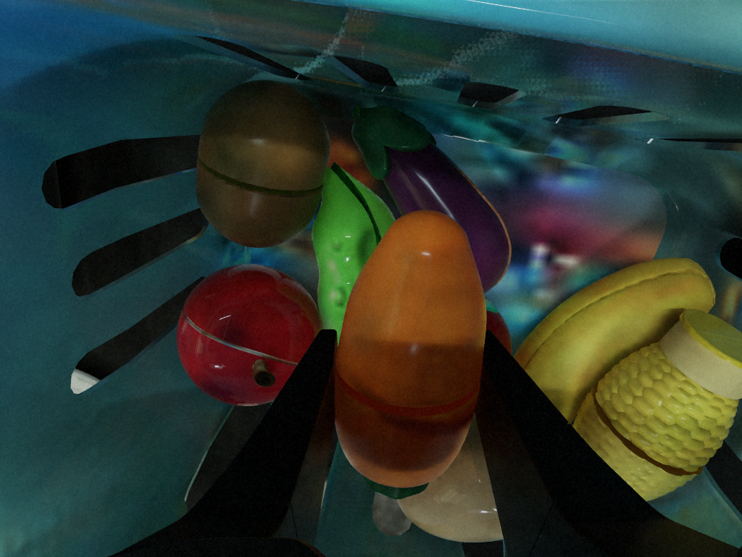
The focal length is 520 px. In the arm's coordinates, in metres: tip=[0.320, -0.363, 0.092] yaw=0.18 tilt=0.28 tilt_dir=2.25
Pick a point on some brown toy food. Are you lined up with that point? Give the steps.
Brown toy food: at (282, 135)
Where the gripper would land: (416, 230)
Error right in the image ≈ -0.041 m
Error up in the image ≈ 0.043 m
Image right, in the arm's axes = (cos(yaw), sin(yaw)) = (cos(0.18), sin(0.18)) = (0.984, 0.179)
Image up, in the arm's axes = (-sin(yaw), cos(yaw)) = (-0.179, 0.984)
Move = error right × image right + error up × image up = -0.041 × (0.984, 0.179) + 0.043 × (-0.179, 0.984) = (-0.048, 0.035) m
Target = tip + move = (0.320, -0.363) + (-0.048, 0.035) = (0.272, -0.328) m
Length of the move = √((-0.048)² + 0.035²) = 0.059 m
Lined up (within 0.02 m)? 0.059 ≥ 0.02, so no
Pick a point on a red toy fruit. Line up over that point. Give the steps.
Red toy fruit: at (251, 317)
Where the gripper would land: (416, 230)
Error right in the image ≈ -0.053 m
Error up in the image ≈ -0.016 m
Image right, in the arm's axes = (cos(yaw), sin(yaw)) = (cos(0.18), sin(0.18)) = (0.984, 0.179)
Image up, in the arm's axes = (-sin(yaw), cos(yaw)) = (-0.179, 0.984)
Move = error right × image right + error up × image up = -0.053 × (0.984, 0.179) + (-0.016) × (-0.179, 0.984) = (-0.049, -0.025) m
Target = tip + move = (0.320, -0.363) + (-0.049, -0.025) = (0.271, -0.388) m
Length of the move = √((-0.049)² + (-0.025)²) = 0.055 m
Lined up before moving (within 0.02 m)? 0.055 ≥ 0.02, so no
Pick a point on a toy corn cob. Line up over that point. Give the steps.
Toy corn cob: at (646, 400)
Where the gripper would land: (416, 230)
Error right in the image ≈ 0.076 m
Error up in the image ≈ -0.030 m
Image right, in the arm's axes = (cos(yaw), sin(yaw)) = (cos(0.18), sin(0.18)) = (0.984, 0.179)
Image up, in the arm's axes = (-sin(yaw), cos(yaw)) = (-0.179, 0.984)
Move = error right × image right + error up × image up = 0.076 × (0.984, 0.179) + (-0.030) × (-0.179, 0.984) = (0.080, -0.016) m
Target = tip + move = (0.320, -0.363) + (0.080, -0.016) = (0.400, -0.379) m
Length of the move = √(0.080² + (-0.016)²) = 0.082 m
Lined up before moving (within 0.02 m)? 0.082 ≥ 0.02, so no
